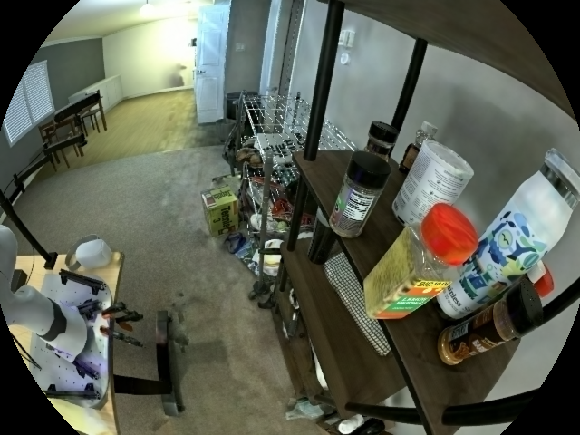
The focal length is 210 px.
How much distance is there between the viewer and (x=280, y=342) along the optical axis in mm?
1073

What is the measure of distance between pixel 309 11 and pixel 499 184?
1.520 meters

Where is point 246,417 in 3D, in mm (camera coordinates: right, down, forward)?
(-236, 1072, 735)

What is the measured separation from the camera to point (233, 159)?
1.512m

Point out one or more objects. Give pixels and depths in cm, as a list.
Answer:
- yellow spice jar (425,279): 14.2 cm
- white patterned bottle (518,227): 11.3 cm

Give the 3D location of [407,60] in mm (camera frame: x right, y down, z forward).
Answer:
(385, -515, 469)

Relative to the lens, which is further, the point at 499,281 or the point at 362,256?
the point at 362,256

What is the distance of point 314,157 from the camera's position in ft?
1.442

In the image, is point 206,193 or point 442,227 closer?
point 442,227

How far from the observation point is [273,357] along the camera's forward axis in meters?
1.018

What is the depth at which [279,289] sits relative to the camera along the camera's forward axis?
3.101ft

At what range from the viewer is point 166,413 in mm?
603

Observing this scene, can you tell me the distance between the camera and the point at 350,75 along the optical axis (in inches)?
30.39

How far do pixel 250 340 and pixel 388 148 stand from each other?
3.930 ft

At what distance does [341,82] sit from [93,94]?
1.029m

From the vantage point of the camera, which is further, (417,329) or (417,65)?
(417,65)

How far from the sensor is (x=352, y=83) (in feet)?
2.528

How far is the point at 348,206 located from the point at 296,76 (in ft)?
4.860
